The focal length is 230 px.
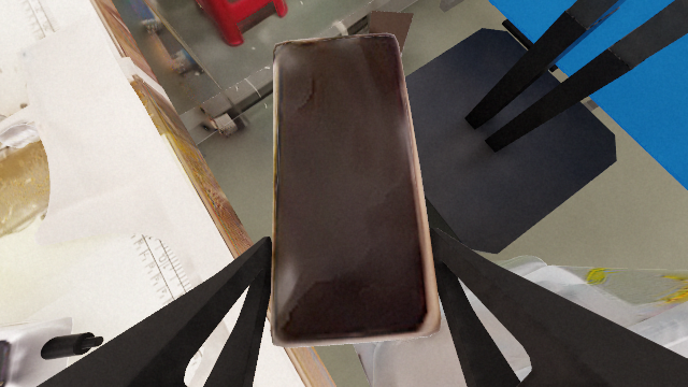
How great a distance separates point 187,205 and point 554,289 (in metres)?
0.629

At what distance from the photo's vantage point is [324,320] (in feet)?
0.327

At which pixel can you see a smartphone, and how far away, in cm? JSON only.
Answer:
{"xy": [343, 235], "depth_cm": 10.6}

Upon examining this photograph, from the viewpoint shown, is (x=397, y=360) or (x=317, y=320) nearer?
(x=317, y=320)

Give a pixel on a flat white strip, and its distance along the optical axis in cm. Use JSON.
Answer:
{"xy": [109, 155], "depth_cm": 18.1}

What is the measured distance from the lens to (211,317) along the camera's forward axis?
0.064 metres

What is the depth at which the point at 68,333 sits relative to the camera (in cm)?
15.2

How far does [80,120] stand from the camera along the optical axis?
0.185 meters

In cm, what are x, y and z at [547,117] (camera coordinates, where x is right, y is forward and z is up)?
(46.1, 51.8, 17.2)

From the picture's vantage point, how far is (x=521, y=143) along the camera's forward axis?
0.714 m

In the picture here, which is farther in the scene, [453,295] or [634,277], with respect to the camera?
[634,277]

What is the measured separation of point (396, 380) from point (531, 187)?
2.167ft

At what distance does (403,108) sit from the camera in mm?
117

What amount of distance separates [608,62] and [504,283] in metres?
0.569

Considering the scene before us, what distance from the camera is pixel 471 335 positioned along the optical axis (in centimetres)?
8.4

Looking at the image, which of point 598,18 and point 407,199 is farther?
point 598,18

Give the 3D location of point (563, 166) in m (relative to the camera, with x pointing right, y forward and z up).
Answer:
(0.669, 0.696, 0.083)

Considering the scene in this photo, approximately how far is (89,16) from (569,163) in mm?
1043

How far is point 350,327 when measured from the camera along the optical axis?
9.9 centimetres
